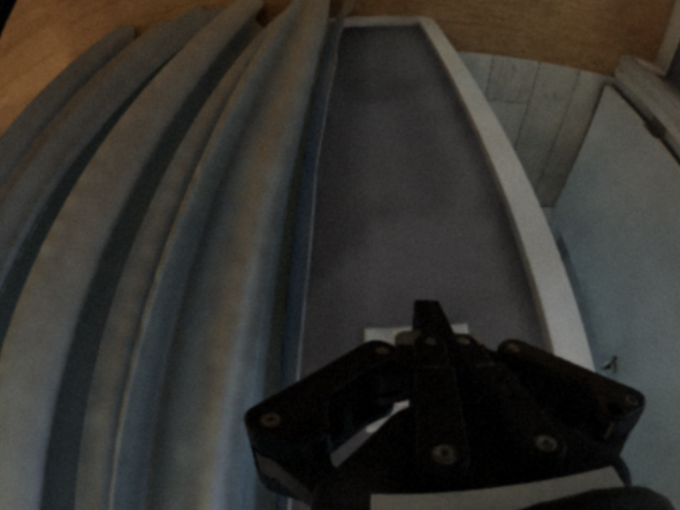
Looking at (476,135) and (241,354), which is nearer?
(241,354)

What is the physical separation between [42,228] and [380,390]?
608 mm

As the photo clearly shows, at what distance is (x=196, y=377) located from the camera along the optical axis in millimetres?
224

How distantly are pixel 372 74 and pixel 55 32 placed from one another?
1.38 meters

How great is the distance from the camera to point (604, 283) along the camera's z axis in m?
1.21

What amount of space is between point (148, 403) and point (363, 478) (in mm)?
228

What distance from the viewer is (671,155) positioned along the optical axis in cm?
77.5

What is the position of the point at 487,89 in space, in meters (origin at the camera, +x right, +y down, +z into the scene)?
(0.578, -0.671, 1.210)

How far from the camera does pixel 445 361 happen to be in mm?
107

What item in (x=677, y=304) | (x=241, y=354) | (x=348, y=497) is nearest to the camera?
(x=348, y=497)

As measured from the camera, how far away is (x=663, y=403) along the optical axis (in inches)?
29.63

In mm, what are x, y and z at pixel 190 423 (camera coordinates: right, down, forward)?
(-103, 112, 204)

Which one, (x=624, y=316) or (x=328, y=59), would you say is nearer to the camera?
(x=328, y=59)

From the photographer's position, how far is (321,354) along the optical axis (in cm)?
36.4

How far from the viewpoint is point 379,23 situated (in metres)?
0.96

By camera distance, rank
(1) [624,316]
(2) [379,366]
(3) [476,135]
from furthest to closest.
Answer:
(1) [624,316]
(3) [476,135]
(2) [379,366]

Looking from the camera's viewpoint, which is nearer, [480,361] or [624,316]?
[480,361]

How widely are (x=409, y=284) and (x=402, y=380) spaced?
29.5 cm

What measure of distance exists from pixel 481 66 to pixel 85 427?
147.6 cm

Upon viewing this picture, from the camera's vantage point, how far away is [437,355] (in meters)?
0.11

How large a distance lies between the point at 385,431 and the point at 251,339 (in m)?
0.18

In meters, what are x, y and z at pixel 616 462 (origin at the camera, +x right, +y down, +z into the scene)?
(0.071, 0.052, 0.058)

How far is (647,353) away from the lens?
88.9cm
